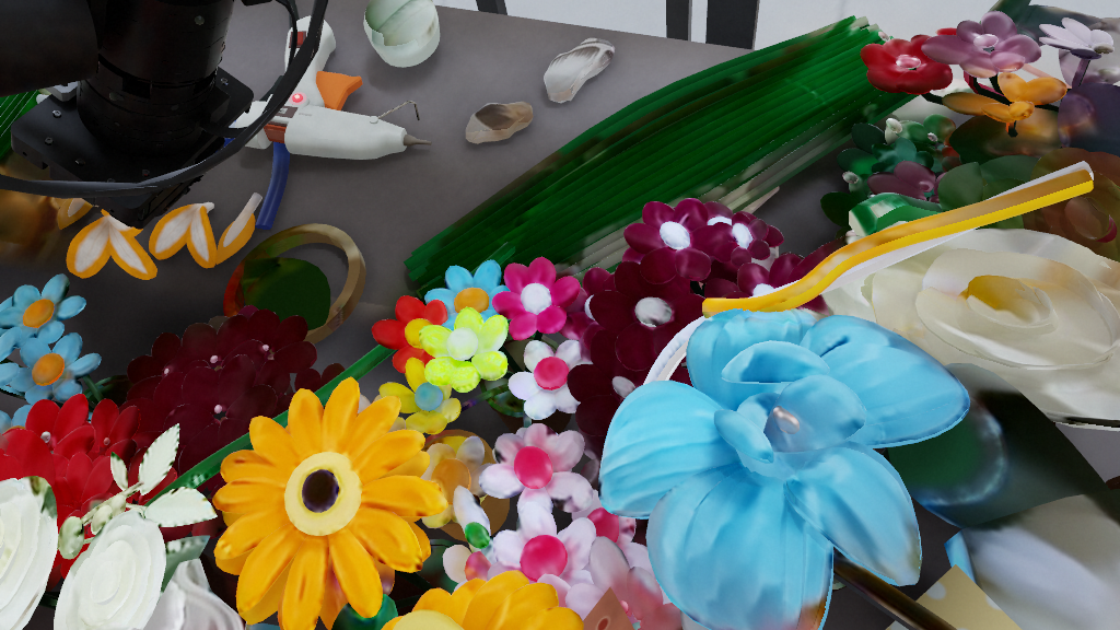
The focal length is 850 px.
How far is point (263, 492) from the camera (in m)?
0.325
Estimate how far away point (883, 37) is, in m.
0.413
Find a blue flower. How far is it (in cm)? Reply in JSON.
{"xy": [739, 518], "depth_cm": 23.2}
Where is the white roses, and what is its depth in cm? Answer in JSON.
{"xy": [118, 595], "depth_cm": 26.9}
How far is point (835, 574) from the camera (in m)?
0.222
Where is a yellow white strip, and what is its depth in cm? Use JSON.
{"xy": [870, 257], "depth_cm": 28.6}
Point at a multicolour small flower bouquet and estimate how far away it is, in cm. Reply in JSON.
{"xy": [465, 316], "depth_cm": 37.2}
